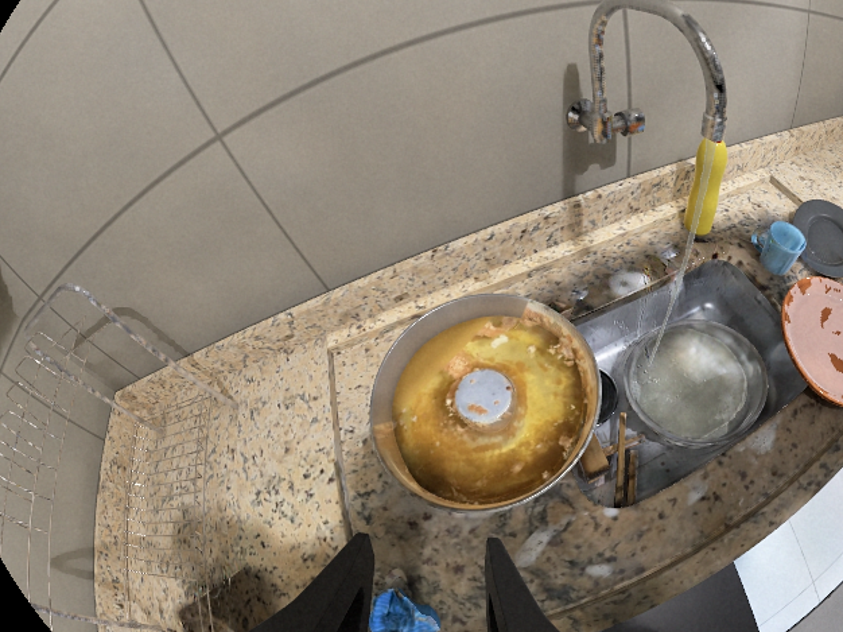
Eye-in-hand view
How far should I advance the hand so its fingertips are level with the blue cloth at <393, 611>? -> Looking down the gripper's axis, the fingertips are behind the blue cloth by 151mm.
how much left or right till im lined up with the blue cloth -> The lateral move that lines the hand up with the blue cloth is 71mm left.
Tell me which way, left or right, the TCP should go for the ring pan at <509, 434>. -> In the photo, the ring pan at <509, 434> is found to the right of the gripper.
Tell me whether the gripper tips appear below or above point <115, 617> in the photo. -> In the photo, the gripper tips are above point <115, 617>.
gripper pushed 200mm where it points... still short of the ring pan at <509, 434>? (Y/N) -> Y
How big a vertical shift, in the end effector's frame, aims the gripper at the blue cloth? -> The vertical component of the blue cloth's offset from the gripper axis, in the wrist image, is 376mm down.
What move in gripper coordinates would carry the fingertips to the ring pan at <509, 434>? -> Measured from the fingertips in the tool frame, the ring pan at <509, 434> lies 73mm right, 192mm down and 306mm forward.
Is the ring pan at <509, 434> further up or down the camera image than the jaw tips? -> The ring pan at <509, 434> is further up in the camera image.
